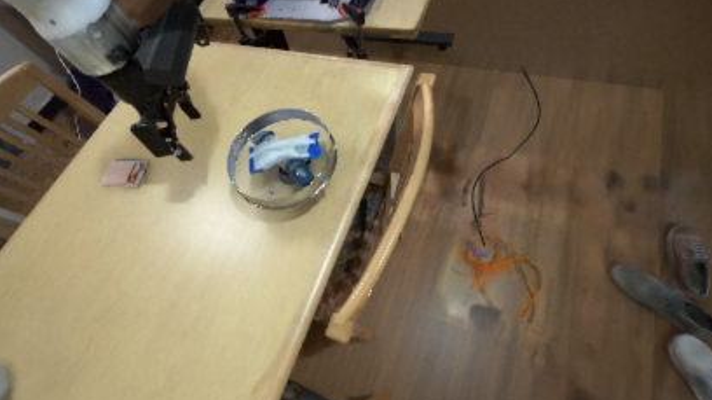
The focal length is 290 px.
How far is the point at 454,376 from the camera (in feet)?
3.437

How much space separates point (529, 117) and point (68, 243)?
180.1 cm

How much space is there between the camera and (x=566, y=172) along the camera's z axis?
136.0cm

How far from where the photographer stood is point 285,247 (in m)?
0.520

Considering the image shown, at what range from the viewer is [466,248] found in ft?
4.108

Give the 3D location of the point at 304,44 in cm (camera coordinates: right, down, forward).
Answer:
(-36.7, -103.6, 198.7)

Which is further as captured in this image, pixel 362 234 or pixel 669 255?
pixel 669 255

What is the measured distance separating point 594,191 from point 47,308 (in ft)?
5.921

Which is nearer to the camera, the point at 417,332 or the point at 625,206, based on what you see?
the point at 417,332

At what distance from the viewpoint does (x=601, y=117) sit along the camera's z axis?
1.462 metres

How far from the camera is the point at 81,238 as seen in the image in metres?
0.581

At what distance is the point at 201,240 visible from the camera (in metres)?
0.546

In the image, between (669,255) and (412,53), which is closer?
(669,255)

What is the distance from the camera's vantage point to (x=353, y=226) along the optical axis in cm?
86.7

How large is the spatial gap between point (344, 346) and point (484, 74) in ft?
5.100

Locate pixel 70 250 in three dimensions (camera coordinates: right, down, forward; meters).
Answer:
(-0.623, 0.112, 0.570)

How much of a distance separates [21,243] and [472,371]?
1368 mm
